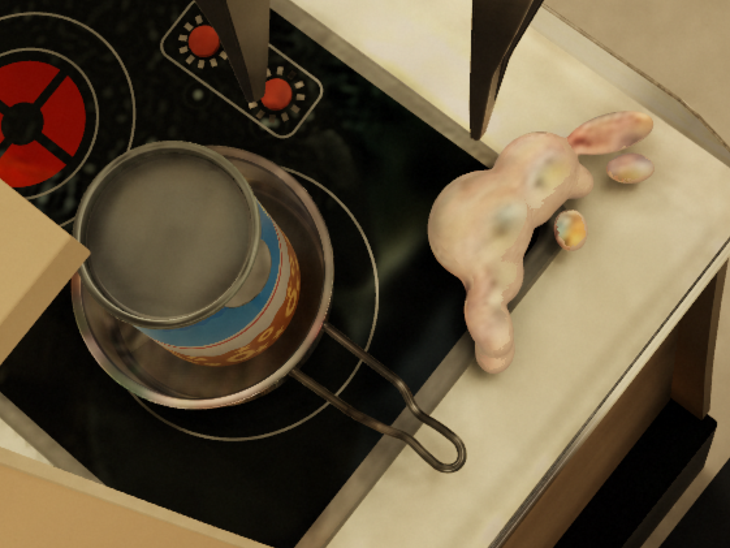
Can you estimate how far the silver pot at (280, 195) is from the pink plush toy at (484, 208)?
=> 8.5 cm
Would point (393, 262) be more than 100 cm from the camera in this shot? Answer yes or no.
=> No
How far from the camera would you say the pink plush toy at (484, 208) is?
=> 62.6 cm
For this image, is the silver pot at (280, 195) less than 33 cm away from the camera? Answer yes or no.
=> No
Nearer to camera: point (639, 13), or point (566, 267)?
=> Point (566, 267)
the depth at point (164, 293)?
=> 58.7 cm
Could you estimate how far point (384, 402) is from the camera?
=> 64.6 cm
